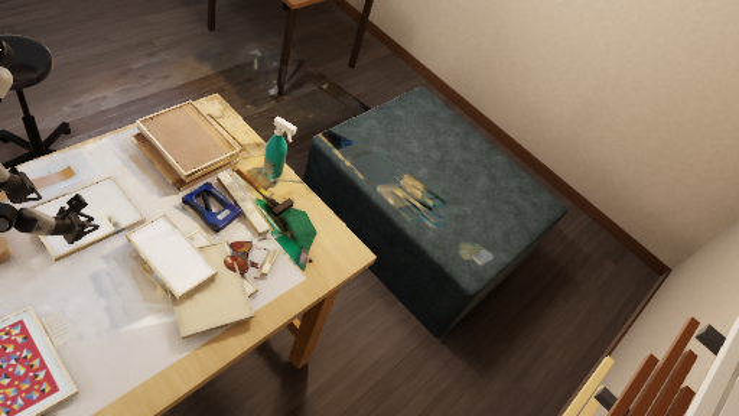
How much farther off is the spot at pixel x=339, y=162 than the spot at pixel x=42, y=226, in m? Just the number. 1.30
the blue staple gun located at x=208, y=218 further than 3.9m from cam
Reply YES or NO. NO
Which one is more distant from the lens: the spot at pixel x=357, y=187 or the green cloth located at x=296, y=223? spot at pixel x=357, y=187
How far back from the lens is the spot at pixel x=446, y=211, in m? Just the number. 2.77
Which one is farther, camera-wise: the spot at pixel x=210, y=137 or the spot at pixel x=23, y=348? spot at pixel x=210, y=137
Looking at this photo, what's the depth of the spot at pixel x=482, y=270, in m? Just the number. 2.59
